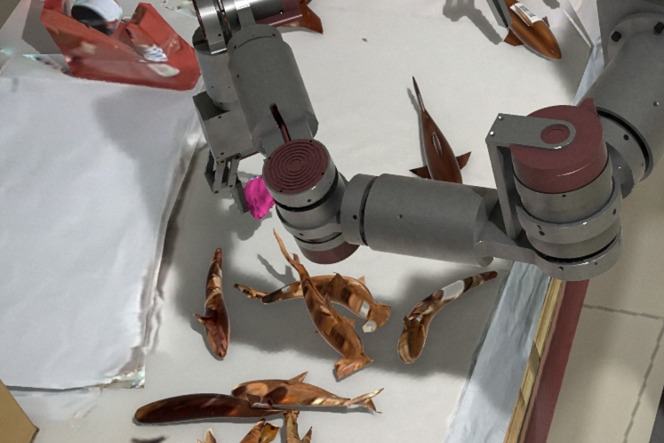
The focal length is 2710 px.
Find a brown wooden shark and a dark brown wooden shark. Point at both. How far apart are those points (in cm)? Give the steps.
Brown wooden shark: pixel (530, 30), depth: about 344.9 cm
Dark brown wooden shark: pixel (436, 169), depth: about 331.8 cm
Offset in the image plane: about 21.2 cm
Depth offset = 344.9 - 331.8 = 13.1 cm
Distance = sqrt(offset in the image plane^2 + depth offset^2) = sqrt(21.2^2 + 13.1^2) = 24.9 cm
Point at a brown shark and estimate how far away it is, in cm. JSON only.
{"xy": [419, 313], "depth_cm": 317.8}
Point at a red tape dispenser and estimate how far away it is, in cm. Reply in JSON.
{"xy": [93, 15], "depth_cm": 351.6}
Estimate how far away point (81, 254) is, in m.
3.34
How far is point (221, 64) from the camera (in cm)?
300.2
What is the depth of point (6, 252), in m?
3.36
